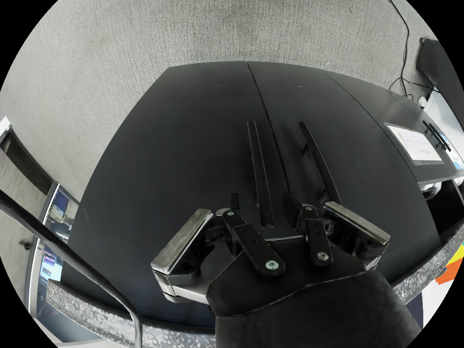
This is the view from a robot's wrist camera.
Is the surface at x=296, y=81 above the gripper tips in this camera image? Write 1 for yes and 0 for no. 1
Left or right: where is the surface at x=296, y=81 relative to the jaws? right
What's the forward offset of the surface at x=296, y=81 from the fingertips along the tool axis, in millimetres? 328 mm
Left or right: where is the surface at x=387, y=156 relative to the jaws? right
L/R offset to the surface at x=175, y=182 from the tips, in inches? left 4.0 in
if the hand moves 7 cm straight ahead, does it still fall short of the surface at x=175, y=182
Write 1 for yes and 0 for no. 0
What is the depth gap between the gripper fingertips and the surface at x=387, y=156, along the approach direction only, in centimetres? 8.1 cm
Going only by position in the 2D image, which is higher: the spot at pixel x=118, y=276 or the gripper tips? the gripper tips
